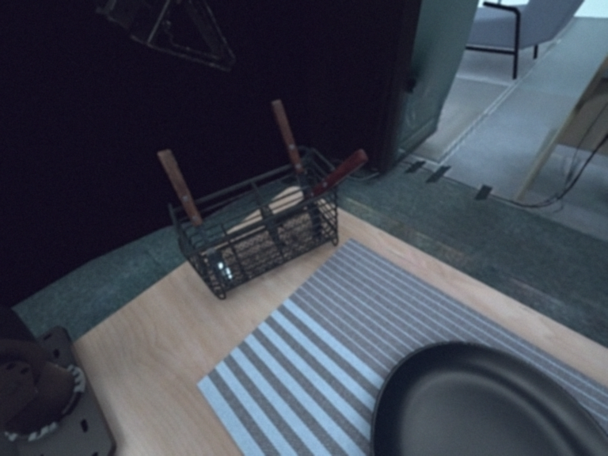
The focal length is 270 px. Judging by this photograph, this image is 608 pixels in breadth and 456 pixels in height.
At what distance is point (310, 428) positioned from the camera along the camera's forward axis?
0.919 feet

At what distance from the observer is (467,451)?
9.87 inches

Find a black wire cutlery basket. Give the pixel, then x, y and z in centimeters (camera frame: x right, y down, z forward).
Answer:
(233, 234), at (-7.9, 0.8, 30.7)

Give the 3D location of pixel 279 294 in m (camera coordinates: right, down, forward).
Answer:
(-0.036, 0.096, 0.393)

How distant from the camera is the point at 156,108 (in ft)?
3.534

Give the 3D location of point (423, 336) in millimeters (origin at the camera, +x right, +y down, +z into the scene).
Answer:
(147, 134, 333)

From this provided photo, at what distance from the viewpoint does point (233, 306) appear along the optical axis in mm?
385

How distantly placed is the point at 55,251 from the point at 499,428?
162.1 centimetres

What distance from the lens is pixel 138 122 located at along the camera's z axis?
1087 millimetres

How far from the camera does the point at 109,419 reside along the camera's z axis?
303mm

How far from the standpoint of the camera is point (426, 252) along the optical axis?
1.232m

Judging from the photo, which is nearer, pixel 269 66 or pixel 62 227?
pixel 62 227

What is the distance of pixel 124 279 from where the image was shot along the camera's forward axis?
1264mm

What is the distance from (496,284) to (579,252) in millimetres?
433

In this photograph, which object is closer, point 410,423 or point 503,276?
point 410,423

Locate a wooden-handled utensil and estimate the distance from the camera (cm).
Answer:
(171, 169), 32.4 cm

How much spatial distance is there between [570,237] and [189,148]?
1.783 metres

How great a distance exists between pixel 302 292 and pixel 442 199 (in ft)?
4.367

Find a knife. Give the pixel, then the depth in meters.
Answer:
(351, 164), 0.304 meters

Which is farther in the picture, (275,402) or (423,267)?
(423,267)
